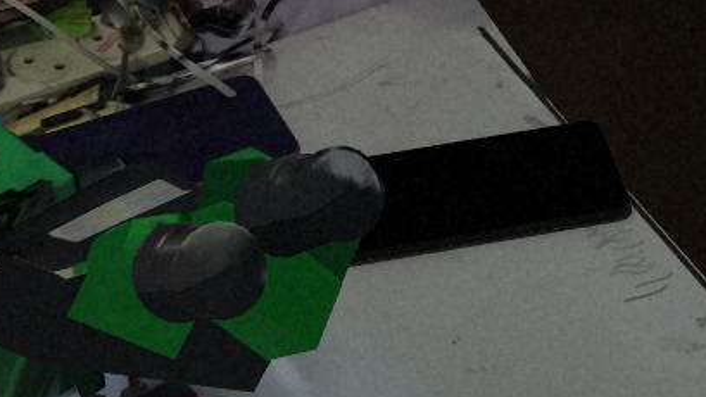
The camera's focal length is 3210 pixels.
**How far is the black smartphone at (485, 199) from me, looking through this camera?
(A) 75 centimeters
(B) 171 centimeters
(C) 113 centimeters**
B

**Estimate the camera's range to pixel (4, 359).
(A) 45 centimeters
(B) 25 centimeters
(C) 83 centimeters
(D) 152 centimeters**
D

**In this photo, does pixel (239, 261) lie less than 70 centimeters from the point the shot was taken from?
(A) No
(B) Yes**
A

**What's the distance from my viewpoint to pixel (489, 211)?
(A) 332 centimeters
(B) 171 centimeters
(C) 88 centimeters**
B

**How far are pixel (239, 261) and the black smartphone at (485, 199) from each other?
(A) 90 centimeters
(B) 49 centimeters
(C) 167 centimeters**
B

